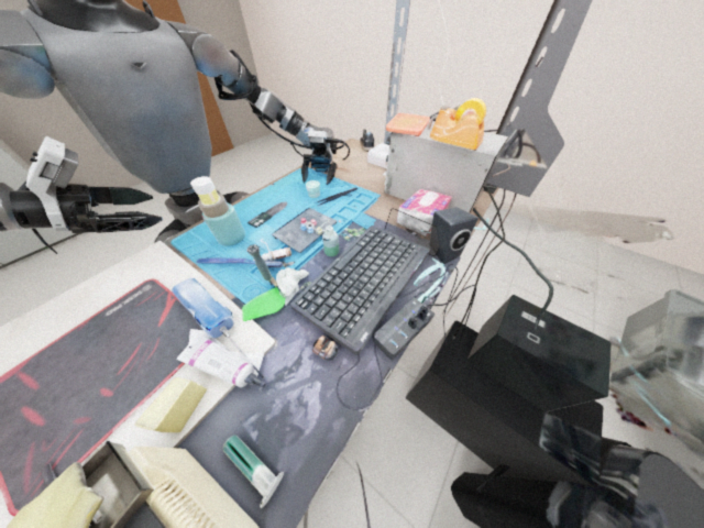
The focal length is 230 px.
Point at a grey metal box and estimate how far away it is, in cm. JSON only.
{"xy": [455, 168], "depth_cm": 49.1}
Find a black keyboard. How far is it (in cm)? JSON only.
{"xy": [351, 299], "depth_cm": 40.1}
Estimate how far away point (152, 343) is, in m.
0.359
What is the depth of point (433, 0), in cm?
133.7
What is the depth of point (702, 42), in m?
0.956
